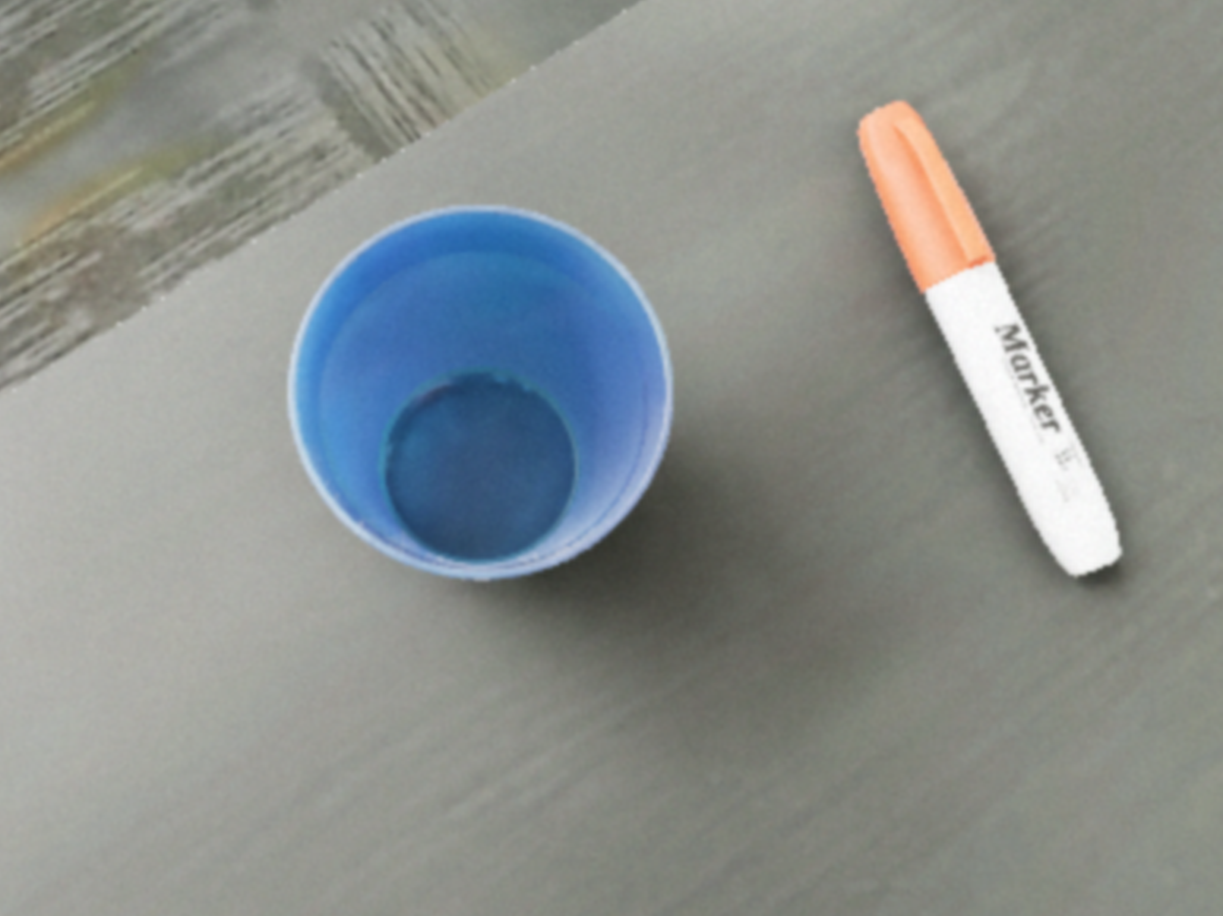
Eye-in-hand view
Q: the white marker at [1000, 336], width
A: 0.8 inches
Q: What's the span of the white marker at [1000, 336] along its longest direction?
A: 3.3 inches
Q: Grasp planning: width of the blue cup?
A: 3.0 inches
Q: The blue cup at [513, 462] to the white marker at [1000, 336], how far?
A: 5.2 inches
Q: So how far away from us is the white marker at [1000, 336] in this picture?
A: 12.1 inches
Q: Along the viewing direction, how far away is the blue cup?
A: 12.0 inches
